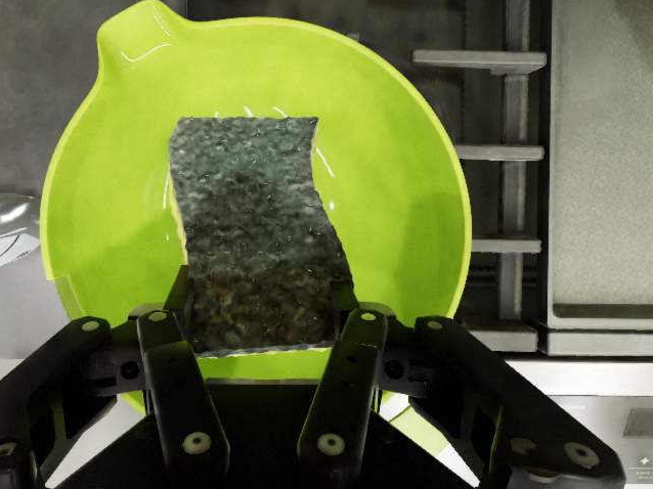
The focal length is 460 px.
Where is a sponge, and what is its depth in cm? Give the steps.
Position in the image: (253, 251)
Edges: (180, 244), (330, 223)
Span in the image = √((330 - 180)² + (244 - 223)²) = 151 px
Actual span ≈ 6.3 cm
Distance = focal length · actual span / span in the image = 460 · 6.3 / 151 = 19.2 cm
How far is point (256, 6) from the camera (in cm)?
36.0
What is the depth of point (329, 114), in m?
0.26
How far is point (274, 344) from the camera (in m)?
0.16
